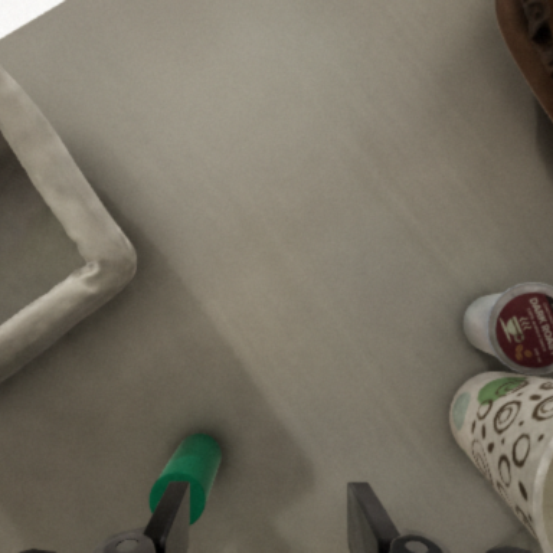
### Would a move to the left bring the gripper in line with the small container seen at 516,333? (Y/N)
N

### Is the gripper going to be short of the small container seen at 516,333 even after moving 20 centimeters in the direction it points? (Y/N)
N

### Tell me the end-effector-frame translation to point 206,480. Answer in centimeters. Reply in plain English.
In the end effector's own frame, reaching point 206,480 takes a move of 3.2 centimeters to the left, 2.5 centimeters down and 8.3 centimeters forward.

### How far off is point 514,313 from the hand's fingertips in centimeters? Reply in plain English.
16.9 centimeters.

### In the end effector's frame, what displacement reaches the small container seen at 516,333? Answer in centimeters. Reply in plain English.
The gripper should go 13.4 centimeters to the right, 5.3 centimeters up and 8.0 centimeters forward.

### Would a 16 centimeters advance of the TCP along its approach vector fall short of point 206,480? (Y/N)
N

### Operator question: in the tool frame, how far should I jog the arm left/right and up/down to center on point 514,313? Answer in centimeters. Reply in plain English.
The in-plane displacement from the gripper axis to point 514,313 amounts to 13.4 centimeters to the right and 6.4 centimeters up.

